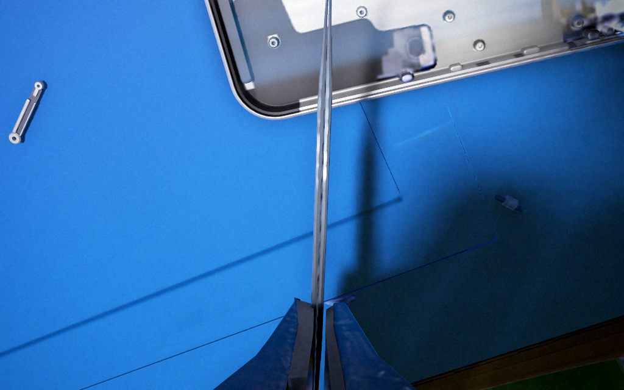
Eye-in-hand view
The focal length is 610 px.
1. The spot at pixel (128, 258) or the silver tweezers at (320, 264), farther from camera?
The spot at pixel (128, 258).
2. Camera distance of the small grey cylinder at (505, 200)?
16 centimetres.
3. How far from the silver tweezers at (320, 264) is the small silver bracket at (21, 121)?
9 centimetres.
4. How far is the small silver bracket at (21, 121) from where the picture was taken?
16 centimetres.
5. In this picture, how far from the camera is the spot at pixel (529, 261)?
17 centimetres.
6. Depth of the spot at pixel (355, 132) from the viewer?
16 centimetres.
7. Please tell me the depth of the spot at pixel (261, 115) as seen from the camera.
15 centimetres.
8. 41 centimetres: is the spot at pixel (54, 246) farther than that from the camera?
No.
